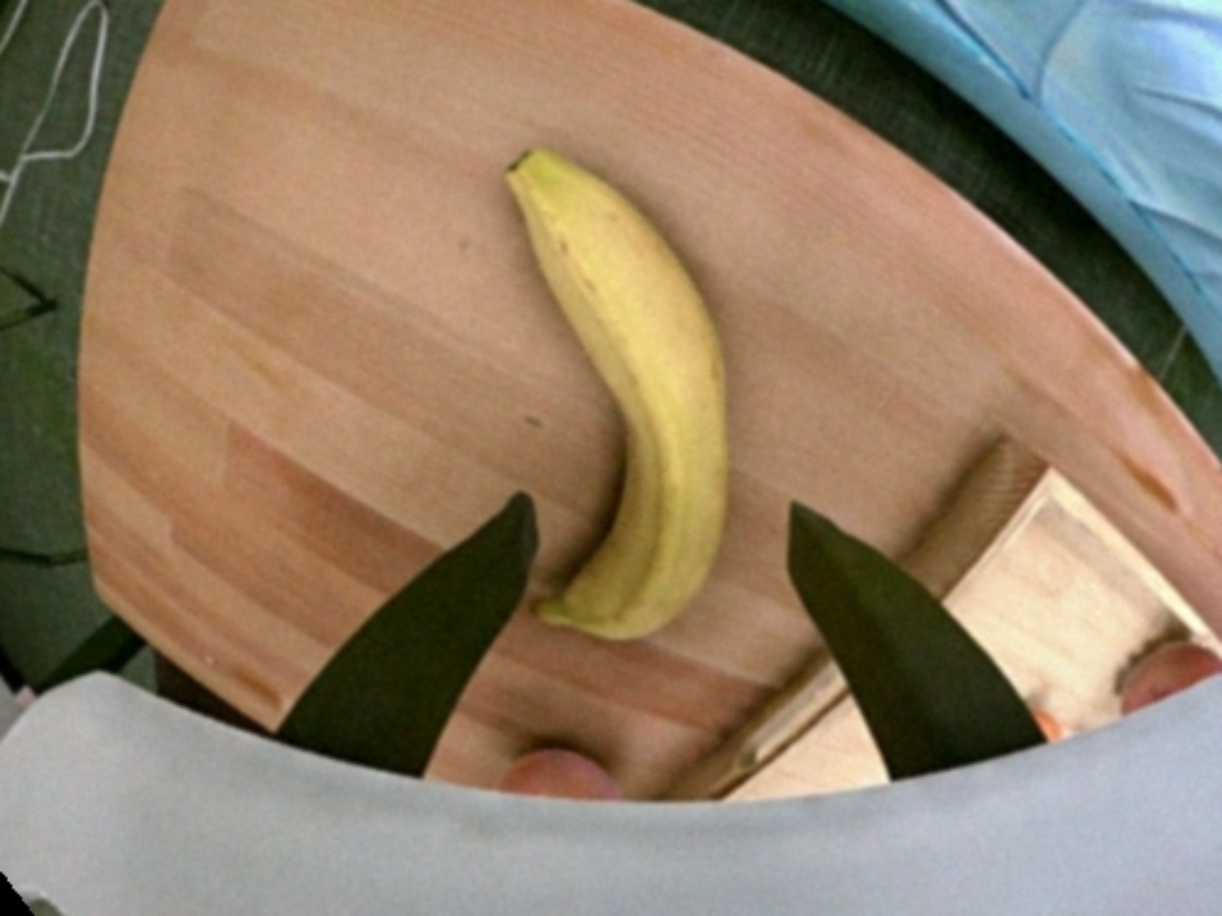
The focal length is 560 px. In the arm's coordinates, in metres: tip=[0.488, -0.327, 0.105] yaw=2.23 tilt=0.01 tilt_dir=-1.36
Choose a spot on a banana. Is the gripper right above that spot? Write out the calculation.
Banana: at (679, 478)
Where the gripper would land: (661, 493)
Error right in the picture: about 0.005 m
Error up in the picture: about 0.005 m
Picture right, in the arm's axes = (cos(yaw), sin(yaw)) = (cos(2.23), sin(2.23)) = (-0.612, 0.790)
Picture up, in the arm's axes = (-sin(yaw), cos(yaw)) = (-0.790, -0.612)
Move = error right * picture right + error up * picture up = 0.005 * (-0.612, 0.790) + 0.005 * (-0.790, -0.612) = (-0.007, 0.001) m
Goal = tip + move = (0.488, -0.327) + (-0.007, 0.001) = (0.481, -0.326) m
Distance to move = sqrt((-0.007)^2 + 0.001^2) = 0.007 m
Lined up (within 0.02 m)? 0.007 < 0.02, so yes
